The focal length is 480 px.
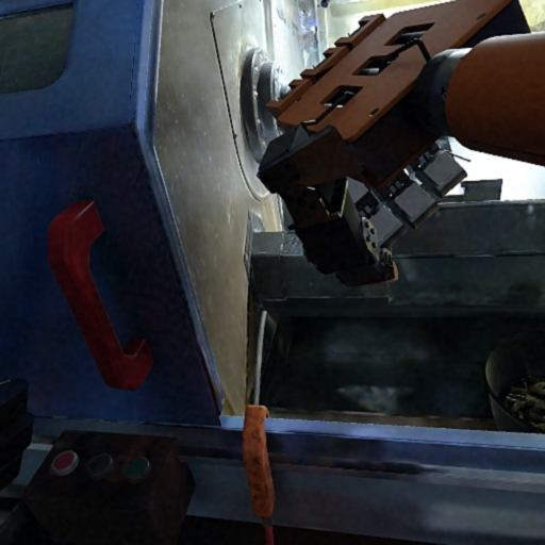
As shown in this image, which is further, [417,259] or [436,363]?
[436,363]

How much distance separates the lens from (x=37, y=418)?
0.60m

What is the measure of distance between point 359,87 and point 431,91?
2.72 inches

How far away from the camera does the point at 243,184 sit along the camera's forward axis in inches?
30.63

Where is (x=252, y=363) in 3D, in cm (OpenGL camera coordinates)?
(-3.4, -15.6, -81.4)

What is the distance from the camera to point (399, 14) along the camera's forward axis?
0.34 metres

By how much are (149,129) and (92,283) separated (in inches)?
5.31

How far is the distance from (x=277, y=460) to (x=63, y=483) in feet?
0.80

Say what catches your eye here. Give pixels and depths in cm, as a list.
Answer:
- orange air blow gun (260, 500): 53.2 cm
- black button box (102, 490): 52.3 cm

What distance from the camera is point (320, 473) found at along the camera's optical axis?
53.2 centimetres

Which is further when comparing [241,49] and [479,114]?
[241,49]

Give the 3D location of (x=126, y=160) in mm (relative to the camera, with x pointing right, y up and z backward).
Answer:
(-115, 88, -372)

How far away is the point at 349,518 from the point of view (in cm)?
59.6

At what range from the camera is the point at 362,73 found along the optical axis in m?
0.32

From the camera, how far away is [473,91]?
19.7 centimetres

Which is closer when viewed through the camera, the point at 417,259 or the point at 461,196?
the point at 461,196

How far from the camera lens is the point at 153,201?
0.39 meters

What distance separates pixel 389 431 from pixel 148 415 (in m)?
0.27
